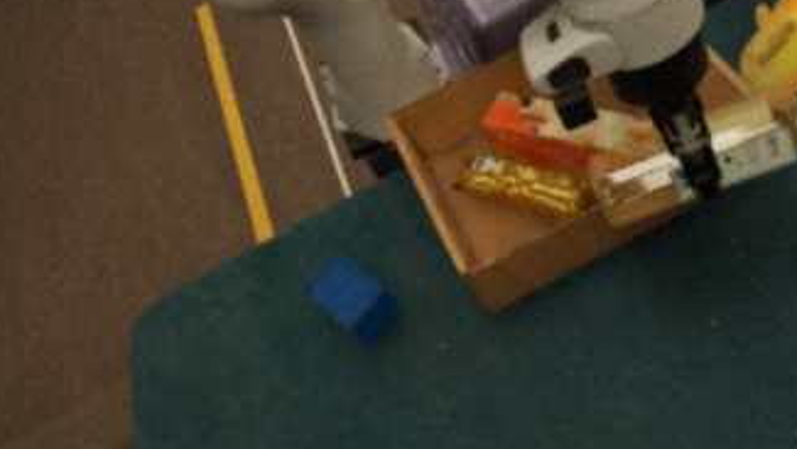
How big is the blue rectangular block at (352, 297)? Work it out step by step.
Real size ≈ 11.3 cm
Endpoints: (316, 267), (387, 327)
Apparent size = √((387 - 316)² + (327 - 267)²) = 93 px
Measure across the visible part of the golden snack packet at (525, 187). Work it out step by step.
Real size ≈ 6.0 cm
Endpoints: (520, 213), (531, 164)
Apparent size = √((531 - 520)² + (213 - 164)²) = 50 px
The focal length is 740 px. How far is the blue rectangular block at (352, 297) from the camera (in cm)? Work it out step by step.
Distance = focal length × real size / apparent size = 740 × 11.3 / 93 = 89.9 cm
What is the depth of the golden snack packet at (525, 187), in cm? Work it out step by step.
Distance = focal length × real size / apparent size = 740 × 6.0 / 50 = 88.8 cm
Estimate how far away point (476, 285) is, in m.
0.804
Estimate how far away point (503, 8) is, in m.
1.099
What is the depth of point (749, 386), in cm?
73.8
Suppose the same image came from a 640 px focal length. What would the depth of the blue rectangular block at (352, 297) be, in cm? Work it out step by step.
Distance = focal length × real size / apparent size = 640 × 11.3 / 93 = 77.8 cm
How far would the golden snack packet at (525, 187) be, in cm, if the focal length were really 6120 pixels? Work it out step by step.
Distance = focal length × real size / apparent size = 6120 × 6.0 / 50 = 734.4 cm
